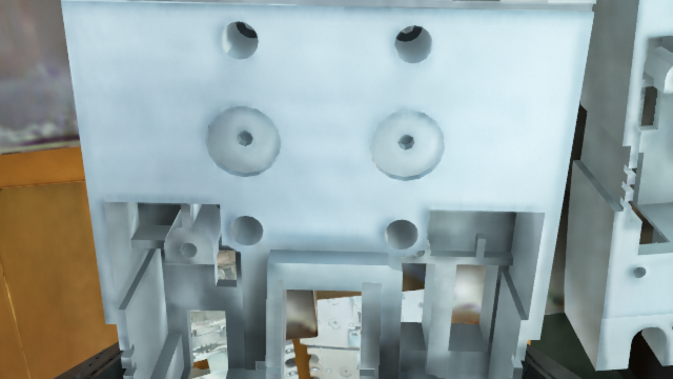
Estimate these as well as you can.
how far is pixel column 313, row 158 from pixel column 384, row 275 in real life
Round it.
0.02 meters.
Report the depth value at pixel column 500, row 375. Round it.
0.13 meters.
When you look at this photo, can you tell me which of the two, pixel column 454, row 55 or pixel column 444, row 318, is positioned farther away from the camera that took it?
Pixel column 444, row 318.
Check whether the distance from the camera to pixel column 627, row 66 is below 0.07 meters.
Nope.
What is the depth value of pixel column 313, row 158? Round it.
0.11 meters.
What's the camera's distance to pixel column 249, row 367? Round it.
0.12 meters.
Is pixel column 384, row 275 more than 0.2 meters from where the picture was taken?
Nope.
